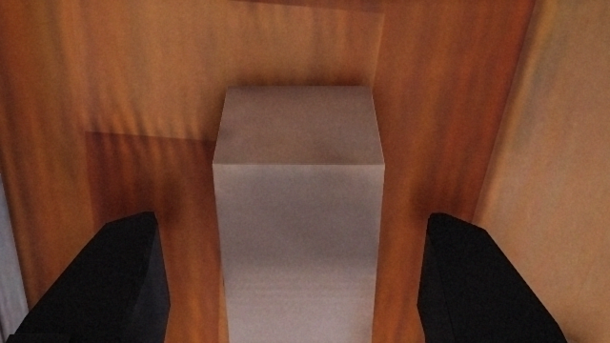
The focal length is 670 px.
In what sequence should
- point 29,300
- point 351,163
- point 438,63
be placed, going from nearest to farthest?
point 351,163 → point 438,63 → point 29,300

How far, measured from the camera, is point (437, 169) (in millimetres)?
150

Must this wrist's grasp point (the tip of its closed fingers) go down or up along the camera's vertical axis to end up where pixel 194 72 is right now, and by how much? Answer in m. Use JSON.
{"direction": "up", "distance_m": 0.037}

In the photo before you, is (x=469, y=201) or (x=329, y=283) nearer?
(x=329, y=283)

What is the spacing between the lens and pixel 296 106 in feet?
0.43

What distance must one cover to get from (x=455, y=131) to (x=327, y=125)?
0.04 metres

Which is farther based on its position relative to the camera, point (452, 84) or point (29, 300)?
point (29, 300)

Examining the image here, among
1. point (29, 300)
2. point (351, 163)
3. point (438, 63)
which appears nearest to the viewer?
point (351, 163)

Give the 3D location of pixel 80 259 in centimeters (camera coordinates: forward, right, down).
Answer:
(12.0, -4.0, 1.6)

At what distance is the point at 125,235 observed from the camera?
0.13 meters

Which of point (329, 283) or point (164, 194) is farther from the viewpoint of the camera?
point (164, 194)

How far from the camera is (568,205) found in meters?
0.16

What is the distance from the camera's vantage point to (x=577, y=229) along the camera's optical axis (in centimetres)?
16.0

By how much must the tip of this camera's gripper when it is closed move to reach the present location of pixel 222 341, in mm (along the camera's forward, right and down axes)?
(41, -20, 29)

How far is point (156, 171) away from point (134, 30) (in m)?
0.03

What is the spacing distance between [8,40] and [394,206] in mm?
89

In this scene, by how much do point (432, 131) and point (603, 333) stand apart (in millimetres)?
82

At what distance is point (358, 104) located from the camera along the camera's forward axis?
13.1 centimetres

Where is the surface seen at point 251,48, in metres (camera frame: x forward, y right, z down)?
(0.134, -0.011, -0.025)

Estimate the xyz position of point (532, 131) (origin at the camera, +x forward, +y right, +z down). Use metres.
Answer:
(0.145, 0.049, -0.009)

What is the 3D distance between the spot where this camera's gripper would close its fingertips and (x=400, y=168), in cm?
3.1

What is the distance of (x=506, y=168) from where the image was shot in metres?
0.15

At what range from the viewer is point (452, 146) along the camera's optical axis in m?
0.15

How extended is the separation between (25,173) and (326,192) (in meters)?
0.07

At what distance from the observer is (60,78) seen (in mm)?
138

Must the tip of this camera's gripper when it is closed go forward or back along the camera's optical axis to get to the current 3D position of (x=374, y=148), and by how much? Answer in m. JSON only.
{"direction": "back", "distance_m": 0.022}
